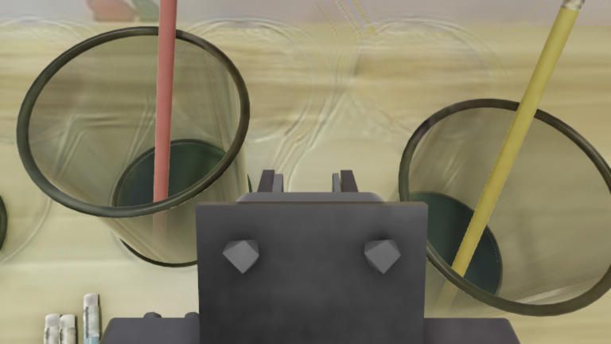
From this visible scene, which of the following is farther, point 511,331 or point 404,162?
point 404,162

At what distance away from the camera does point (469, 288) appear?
14.8 centimetres

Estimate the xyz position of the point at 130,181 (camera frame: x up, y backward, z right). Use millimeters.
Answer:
(-6, -261, -109)

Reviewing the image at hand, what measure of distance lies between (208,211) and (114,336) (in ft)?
0.14

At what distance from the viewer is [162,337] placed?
0.250ft

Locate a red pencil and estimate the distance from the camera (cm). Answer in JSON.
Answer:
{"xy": [163, 75], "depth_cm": 19.0}

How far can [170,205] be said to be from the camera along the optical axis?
15.5 cm

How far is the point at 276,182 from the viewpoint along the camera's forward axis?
0.464 ft

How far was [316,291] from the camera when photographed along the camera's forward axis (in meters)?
0.05

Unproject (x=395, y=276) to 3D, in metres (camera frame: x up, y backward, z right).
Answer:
(-0.012, -0.050, 0.011)

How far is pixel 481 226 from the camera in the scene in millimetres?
203

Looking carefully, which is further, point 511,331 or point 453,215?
point 453,215

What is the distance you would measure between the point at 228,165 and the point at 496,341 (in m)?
0.12

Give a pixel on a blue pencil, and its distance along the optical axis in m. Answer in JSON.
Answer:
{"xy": [91, 302], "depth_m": 0.225}

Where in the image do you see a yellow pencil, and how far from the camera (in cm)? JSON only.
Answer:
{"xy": [523, 120], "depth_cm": 17.8}

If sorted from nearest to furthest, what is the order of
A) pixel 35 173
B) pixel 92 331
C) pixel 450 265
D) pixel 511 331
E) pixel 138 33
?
pixel 511 331, pixel 35 173, pixel 138 33, pixel 92 331, pixel 450 265

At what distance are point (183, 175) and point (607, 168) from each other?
0.22 meters

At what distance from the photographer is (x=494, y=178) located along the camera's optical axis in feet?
0.63

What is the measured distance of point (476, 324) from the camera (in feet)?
0.26

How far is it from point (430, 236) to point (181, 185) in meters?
0.16
